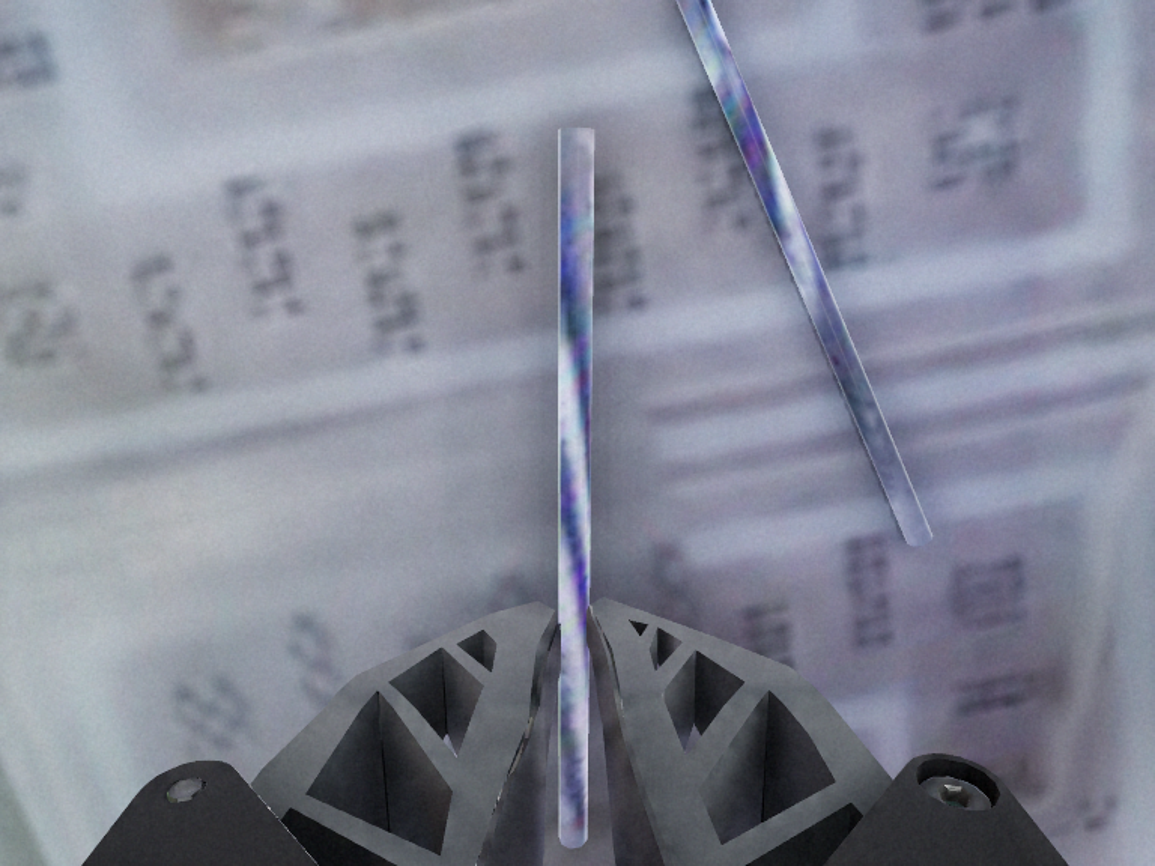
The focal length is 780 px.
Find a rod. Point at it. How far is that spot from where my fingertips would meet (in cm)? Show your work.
Where the fingertips would meet: pixel (574, 628), depth ≈ 12.4 cm
Rod: pixel (582, 170), depth ≈ 10.3 cm
Forward = object depth − fingertip depth = 10.3 − 12.4 = -2.1 cm
Right of the fingertips ≈ 0.1 cm
Down from the fingertips ≈ -6.5 cm
Total distance = √(forward² + right² + down²) = √((-2.1)² + 0.1² + (-6.5)²) = 6.8 cm
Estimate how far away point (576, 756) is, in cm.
12.5
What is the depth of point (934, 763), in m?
0.062
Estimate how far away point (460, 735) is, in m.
0.097
